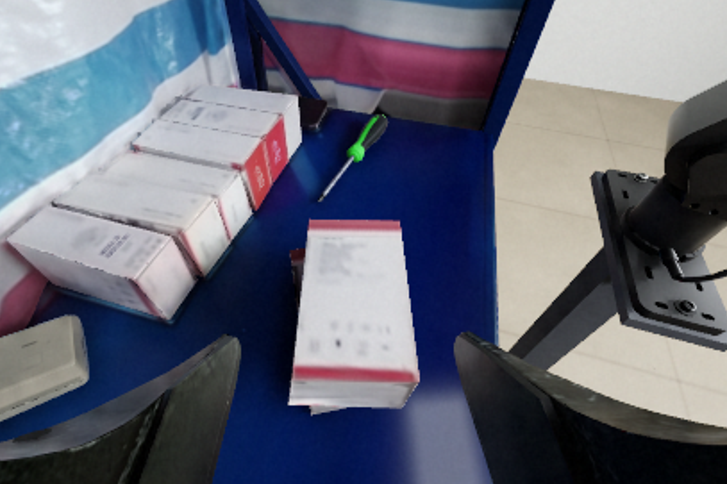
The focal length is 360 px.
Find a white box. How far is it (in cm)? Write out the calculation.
Position in the image: (347, 284)
Edges: (353, 406), (358, 219)
Size in the image = sqrt((358 - 353)^2 + (406 - 219)^2) = 187 px
Physical size ≈ 12.8 cm
Depth = focal length * physical size / size in the image = 360 * 12.8 / 187 = 24.6 cm
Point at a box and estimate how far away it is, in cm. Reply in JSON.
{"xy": [129, 206], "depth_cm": 31.9}
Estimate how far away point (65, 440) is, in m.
0.065
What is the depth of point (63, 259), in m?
0.284
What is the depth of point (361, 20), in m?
0.503
